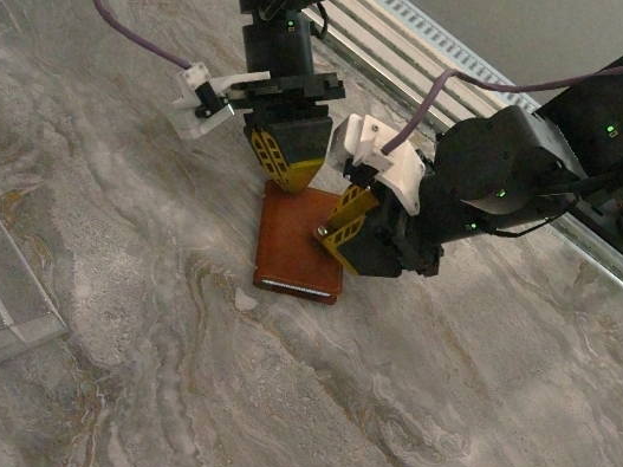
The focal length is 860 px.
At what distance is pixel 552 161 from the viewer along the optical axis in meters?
0.58

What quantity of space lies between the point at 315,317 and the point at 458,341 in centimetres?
13.6

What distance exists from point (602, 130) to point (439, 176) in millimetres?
122

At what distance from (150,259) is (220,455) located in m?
0.17

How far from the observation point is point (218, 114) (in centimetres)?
70.3

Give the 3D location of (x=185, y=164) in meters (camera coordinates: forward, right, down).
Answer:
(0.763, -0.110, -0.060)

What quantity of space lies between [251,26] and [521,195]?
274 millimetres

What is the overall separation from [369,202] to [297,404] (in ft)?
0.58

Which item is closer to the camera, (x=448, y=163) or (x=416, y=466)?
(x=448, y=163)

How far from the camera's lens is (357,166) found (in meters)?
0.63

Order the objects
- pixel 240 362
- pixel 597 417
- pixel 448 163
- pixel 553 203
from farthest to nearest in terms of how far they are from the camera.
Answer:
pixel 597 417, pixel 240 362, pixel 553 203, pixel 448 163

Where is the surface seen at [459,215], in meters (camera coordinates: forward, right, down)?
(0.649, 0.113, -0.014)

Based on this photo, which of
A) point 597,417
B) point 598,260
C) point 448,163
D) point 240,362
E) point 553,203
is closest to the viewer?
point 448,163

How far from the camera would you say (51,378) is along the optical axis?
2.042 ft

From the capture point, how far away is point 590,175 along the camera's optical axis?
23.88 inches

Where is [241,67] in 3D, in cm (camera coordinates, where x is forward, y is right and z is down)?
(84.9, -6.7, -16.1)

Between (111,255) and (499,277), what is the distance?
1.189ft

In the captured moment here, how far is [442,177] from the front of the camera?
57.9 cm

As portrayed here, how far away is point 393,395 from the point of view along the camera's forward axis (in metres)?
0.71

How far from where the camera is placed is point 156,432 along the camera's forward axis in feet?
2.05

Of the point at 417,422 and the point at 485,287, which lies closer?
the point at 417,422

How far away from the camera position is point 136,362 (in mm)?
650

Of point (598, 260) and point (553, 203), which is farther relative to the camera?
point (598, 260)
